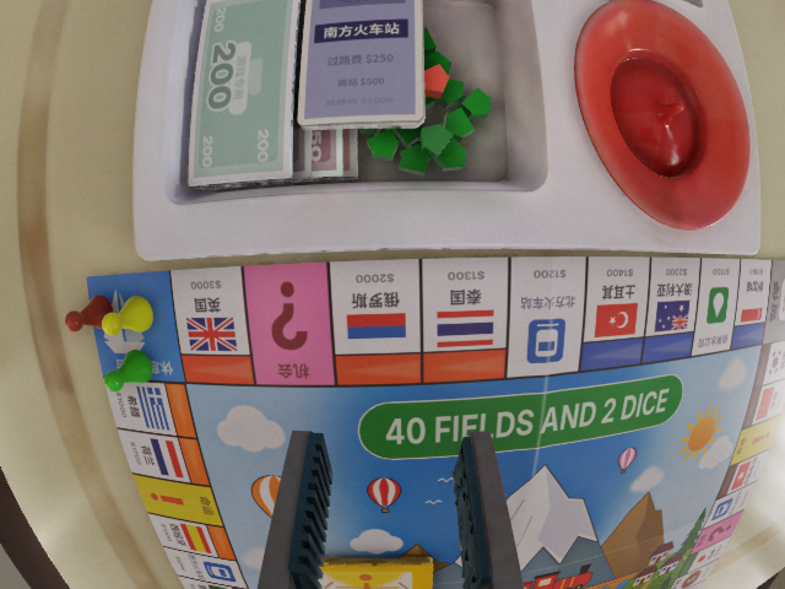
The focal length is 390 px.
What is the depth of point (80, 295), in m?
0.154
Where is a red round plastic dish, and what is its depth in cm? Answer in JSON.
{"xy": [631, 70], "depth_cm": 12.6}
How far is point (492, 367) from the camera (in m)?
0.159
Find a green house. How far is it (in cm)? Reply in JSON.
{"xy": [380, 142], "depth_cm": 13.5}
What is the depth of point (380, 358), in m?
0.158
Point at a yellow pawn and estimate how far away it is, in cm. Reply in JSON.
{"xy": [140, 313], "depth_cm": 14.6}
